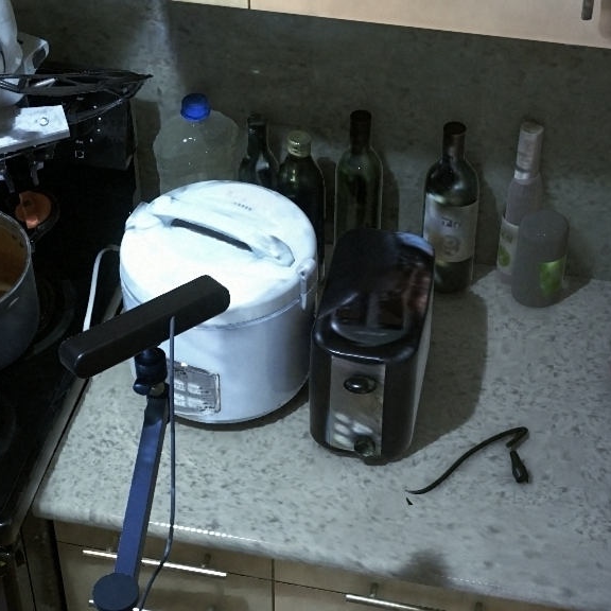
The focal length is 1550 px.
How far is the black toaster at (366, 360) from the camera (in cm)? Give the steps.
True span ≈ 31.2 cm
Endpoints: (349, 453), (390, 231)
Span in pixels = √((390 − 349)² + (453 − 231)²) = 226 px
Distance from the camera = focal length × true span / span in pixels = 1550 × 31.2 / 226 = 214.0 cm
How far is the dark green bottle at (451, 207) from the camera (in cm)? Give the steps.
True span ≈ 8.0 cm
Endpoints: (422, 205), (478, 209)
Span in pixels = √((478 − 422)² + (209 − 205)²) = 56 px
Distance from the camera = focal length × true span / span in pixels = 1550 × 8.0 / 56 = 221.4 cm
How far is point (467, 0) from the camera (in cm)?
173.6
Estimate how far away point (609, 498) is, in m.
2.010
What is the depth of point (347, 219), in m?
2.273
